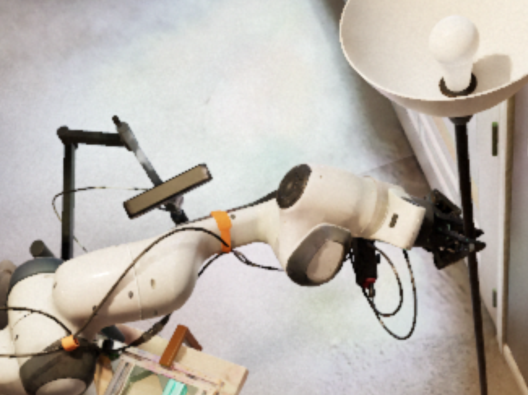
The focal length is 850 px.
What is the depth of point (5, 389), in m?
1.247
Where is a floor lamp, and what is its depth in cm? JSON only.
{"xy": [410, 23], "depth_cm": 103.9}
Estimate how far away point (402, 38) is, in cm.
103.9
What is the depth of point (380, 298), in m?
2.732
